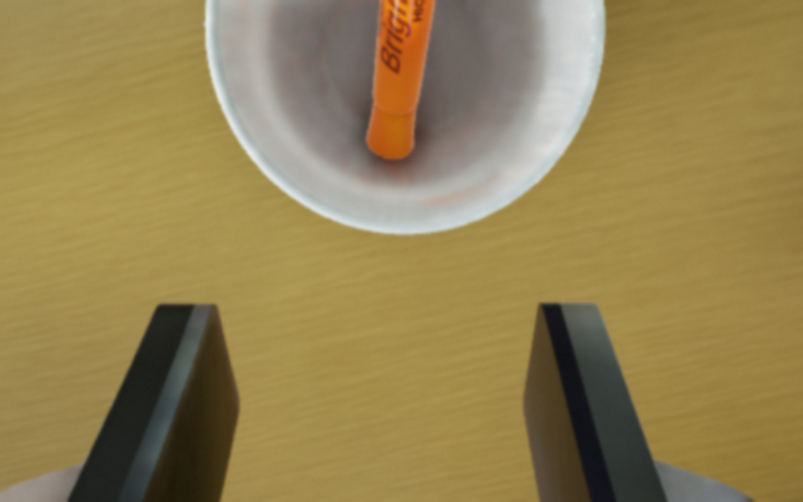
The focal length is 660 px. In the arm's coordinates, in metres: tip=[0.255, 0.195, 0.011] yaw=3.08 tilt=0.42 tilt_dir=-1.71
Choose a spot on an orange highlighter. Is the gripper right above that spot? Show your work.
Orange highlighter: at (411, 24)
Where the gripper would land: (380, 222)
Gap right in the image ≈ 0.011 m
Gap up in the image ≈ 0.062 m
Image right, in the arm's axes = (cos(yaw), sin(yaw)) = (cos(3.08), sin(3.08)) = (-0.998, 0.062)
Image up, in the arm's axes = (-sin(yaw), cos(yaw)) = (-0.062, -0.998)
Move = gap right · image right + gap up · image up = 0.011 · (-0.998, 0.062) + 0.062 · (-0.062, -0.998) = (-0.015, -0.061) m
Goal = tip + move = (0.255, 0.195) + (-0.015, -0.061) = (0.240, 0.134) m
Length of the move = √((-0.015)² + (-0.061)²) = 0.063 m
Lined up (within 0.02 m)? 0.063 ≥ 0.02, so no
